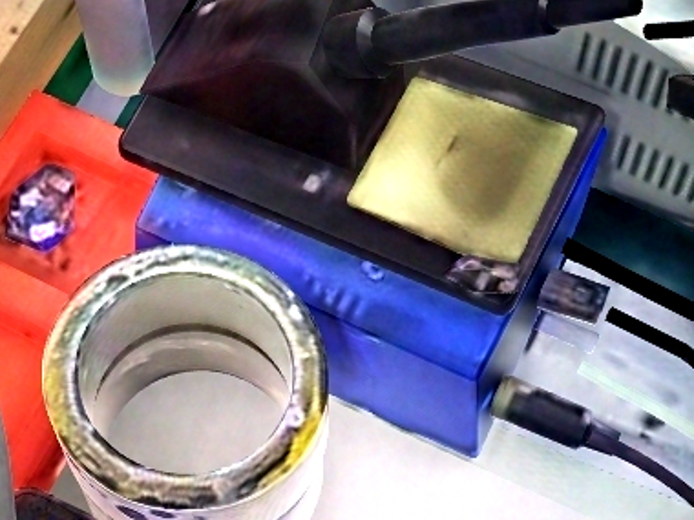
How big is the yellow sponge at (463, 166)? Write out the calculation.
Physical span ≈ 6.4 cm
Edges: (383, 132), (546, 203)
Span in pixels = √((546 - 383)² + (203 - 132)²) = 178 px
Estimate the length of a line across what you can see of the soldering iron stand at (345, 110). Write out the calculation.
Physical span ≈ 15.8 cm
Edges: (170, 36), (565, 204)
Span in pixels = √((565 - 170)² + (204 - 36)²) = 429 px
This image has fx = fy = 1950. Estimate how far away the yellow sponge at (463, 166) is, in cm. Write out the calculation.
Depth = focal length · physical span / span in pixels = 1950 · 6.4 / 178 = 70.1 cm
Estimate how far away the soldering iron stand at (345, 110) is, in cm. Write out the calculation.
Depth = focal length · physical span / span in pixels = 1950 · 15.8 / 429 = 71.8 cm
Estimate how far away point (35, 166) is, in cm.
80.6
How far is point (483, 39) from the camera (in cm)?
61.0
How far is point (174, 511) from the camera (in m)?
0.66
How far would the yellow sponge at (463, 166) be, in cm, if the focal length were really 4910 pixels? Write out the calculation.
Depth = focal length · physical span / span in pixels = 4910 · 6.4 / 178 = 176.5 cm
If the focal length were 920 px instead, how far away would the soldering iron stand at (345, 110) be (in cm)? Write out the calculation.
Depth = focal length · physical span / span in pixels = 920 · 15.8 / 429 = 33.9 cm
